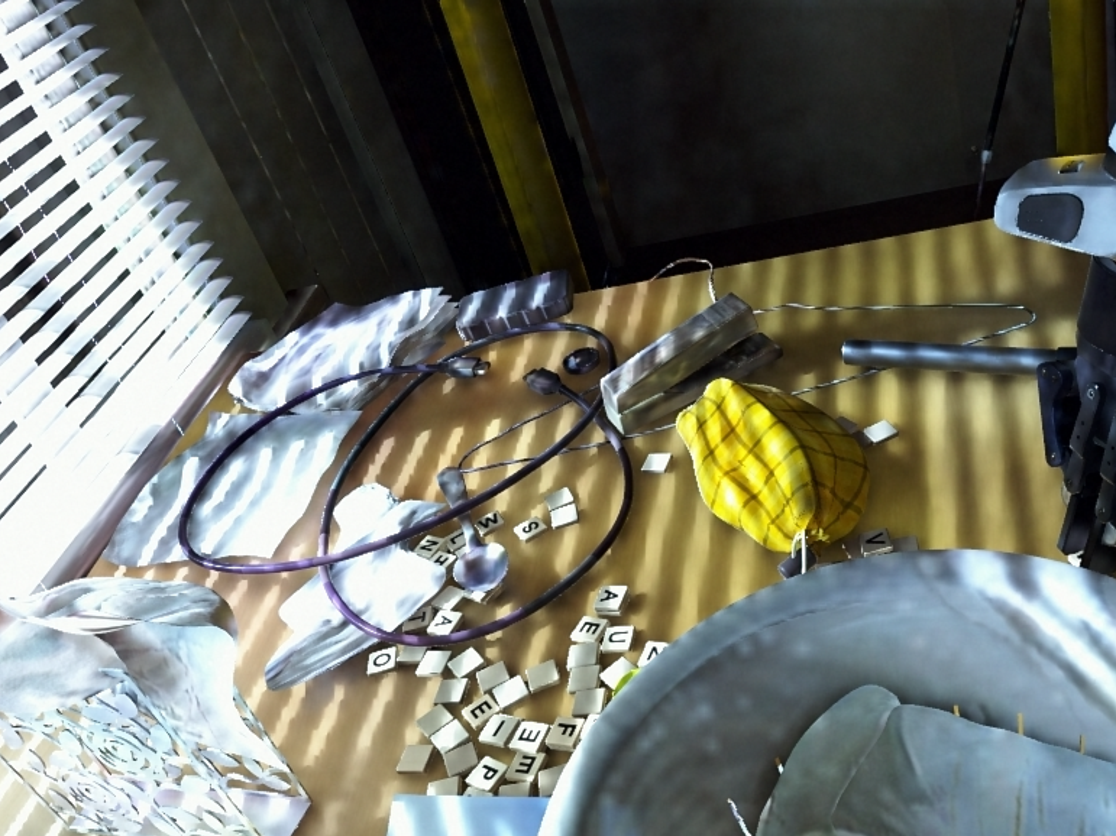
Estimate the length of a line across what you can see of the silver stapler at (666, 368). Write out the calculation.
Physical span ~ 13.0 cm
Edges: (603, 400), (757, 324)
Apparent span = sqrt((757 - 603)**2 + (400 - 324)**2) = 172 px
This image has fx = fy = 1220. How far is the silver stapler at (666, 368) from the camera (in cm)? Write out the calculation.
Depth = focal length * physical span / apparent span = 1220 * 13.0 / 172 = 92.2 cm
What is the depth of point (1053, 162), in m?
0.609
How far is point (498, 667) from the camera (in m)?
0.741
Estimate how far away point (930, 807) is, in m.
0.531
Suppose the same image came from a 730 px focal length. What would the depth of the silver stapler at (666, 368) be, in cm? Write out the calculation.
Depth = focal length * physical span / apparent span = 730 * 13.0 / 172 = 55.2 cm
